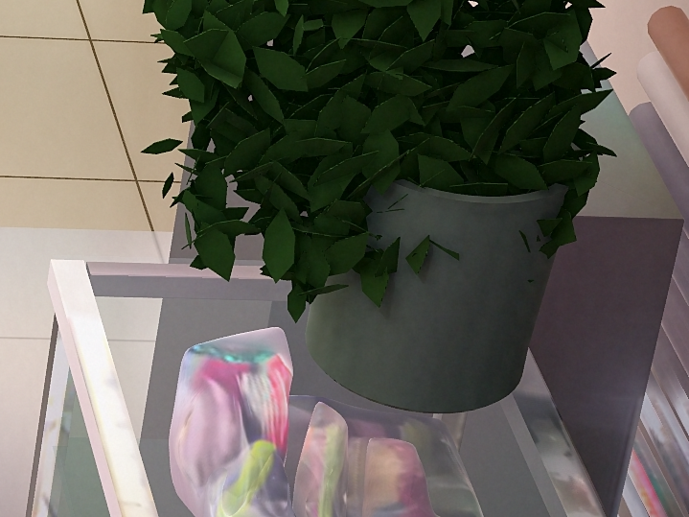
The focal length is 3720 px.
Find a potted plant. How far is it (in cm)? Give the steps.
Pixel: (424, 241)
Edge pixels: (184, 188), (590, 188)
Span in pixels = 590 - 184 = 406 px
Real span: about 36.9 cm
Distance = focal length * real span / span in pixels = 3720 * 36.9 / 406 = 338.1 cm
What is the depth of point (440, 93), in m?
3.32
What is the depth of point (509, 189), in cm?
339.2
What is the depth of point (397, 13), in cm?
327.6
